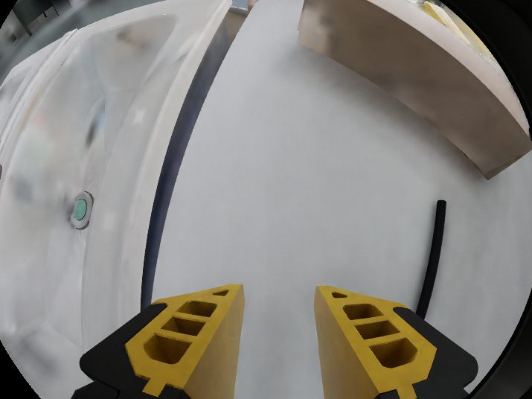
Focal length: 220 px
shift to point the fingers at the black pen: 11.9 centimetres to the right; 6.1 centimetres down
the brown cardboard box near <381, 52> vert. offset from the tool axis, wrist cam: 13.5 centimetres up
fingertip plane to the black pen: 3.4 centimetres
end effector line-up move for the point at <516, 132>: 22.0 centimetres to the right; 7.9 centimetres up
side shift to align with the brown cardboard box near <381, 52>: 9.5 centimetres to the right
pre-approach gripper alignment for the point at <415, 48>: 12.3 centimetres to the right; 14.1 centimetres up
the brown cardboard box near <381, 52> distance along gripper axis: 13.1 centimetres
